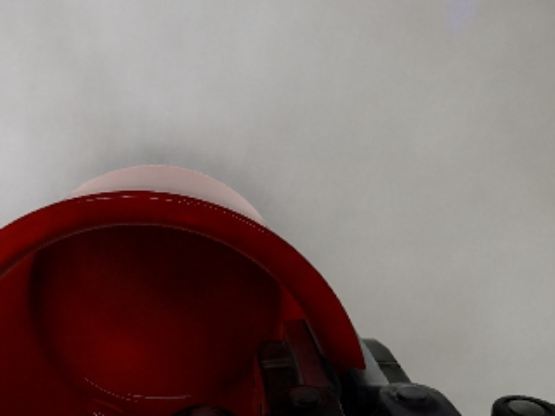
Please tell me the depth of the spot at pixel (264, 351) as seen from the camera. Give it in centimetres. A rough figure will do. 15
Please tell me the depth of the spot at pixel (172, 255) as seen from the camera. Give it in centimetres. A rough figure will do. 21
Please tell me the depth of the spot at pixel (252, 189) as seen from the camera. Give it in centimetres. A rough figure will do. 23
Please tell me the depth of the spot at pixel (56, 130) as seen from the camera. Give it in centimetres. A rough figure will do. 22
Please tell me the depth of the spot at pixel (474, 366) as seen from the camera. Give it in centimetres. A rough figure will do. 25
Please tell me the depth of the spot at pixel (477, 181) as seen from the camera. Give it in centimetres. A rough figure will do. 24
